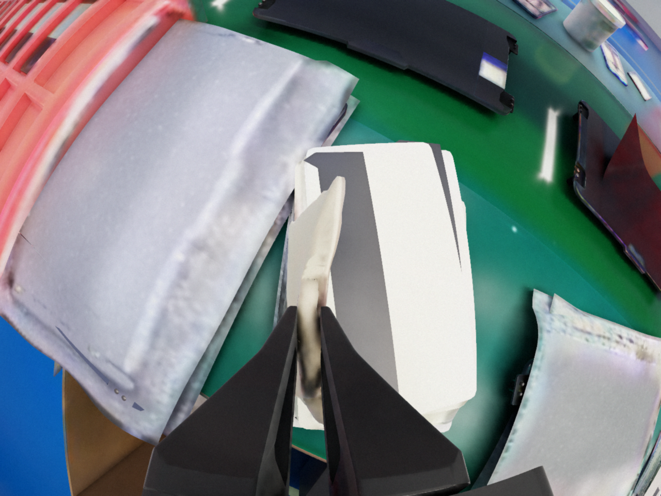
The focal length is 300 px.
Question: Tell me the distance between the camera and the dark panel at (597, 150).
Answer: 28.6 cm

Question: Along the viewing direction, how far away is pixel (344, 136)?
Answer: 28.0 cm

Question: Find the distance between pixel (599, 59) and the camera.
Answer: 38.1 cm

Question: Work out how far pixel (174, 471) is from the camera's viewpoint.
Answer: 3.3 cm

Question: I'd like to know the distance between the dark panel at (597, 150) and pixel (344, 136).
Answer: 36.6 cm

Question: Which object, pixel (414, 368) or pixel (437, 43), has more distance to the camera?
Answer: Pixel (437, 43)

